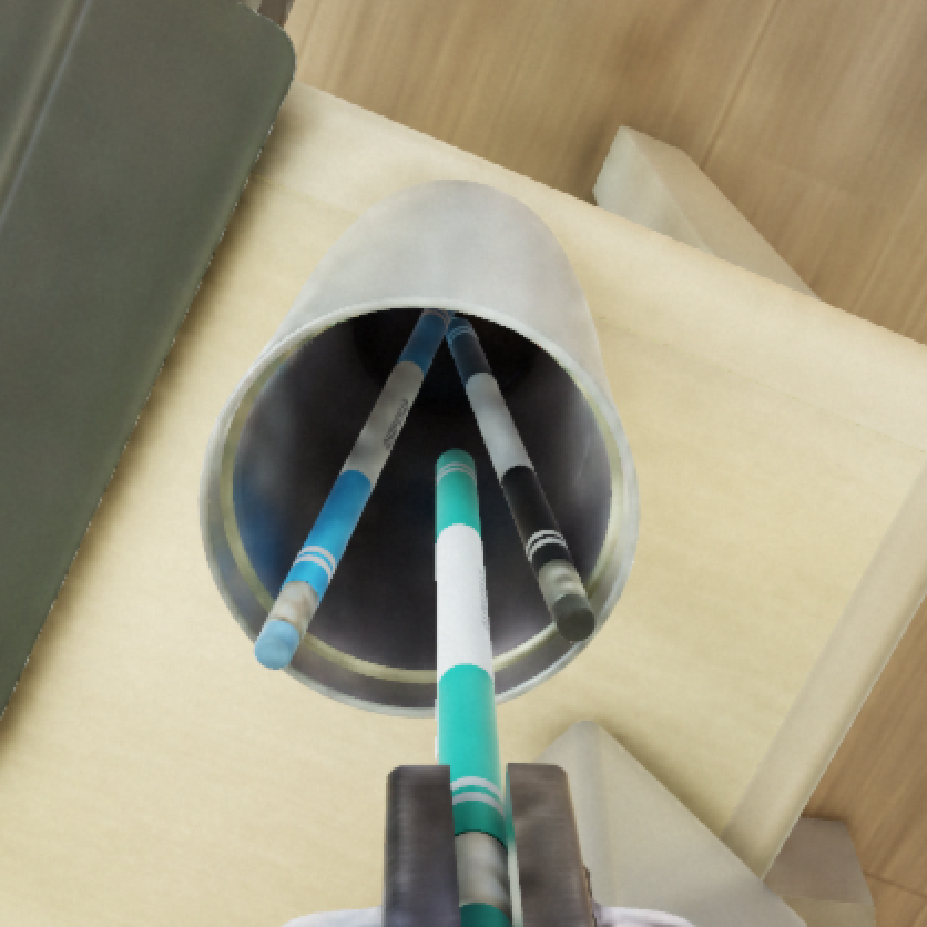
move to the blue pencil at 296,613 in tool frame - left by 30 millimeters, then down by 20 millimeters, then forward by 111 millimeters
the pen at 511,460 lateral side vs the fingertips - right
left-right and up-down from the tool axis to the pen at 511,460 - right by 12 millimeters, then down by 10 millimeters
